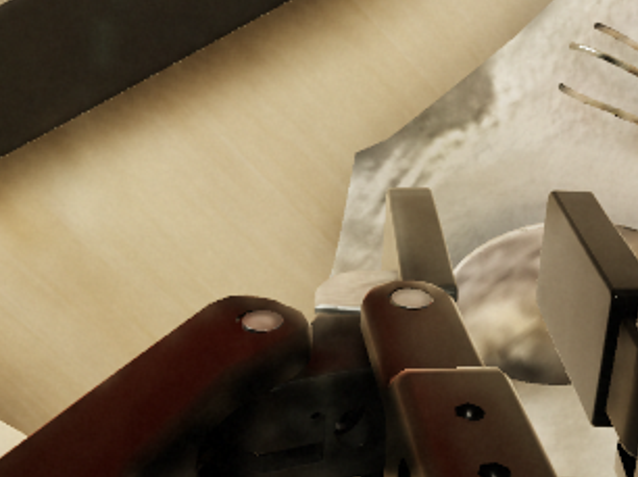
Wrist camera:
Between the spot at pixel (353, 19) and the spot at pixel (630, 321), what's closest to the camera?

the spot at pixel (630, 321)

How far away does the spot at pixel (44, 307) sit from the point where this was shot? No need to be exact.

24 cm

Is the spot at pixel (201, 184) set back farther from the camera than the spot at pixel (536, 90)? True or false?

true

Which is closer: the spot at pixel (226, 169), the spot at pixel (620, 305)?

the spot at pixel (620, 305)

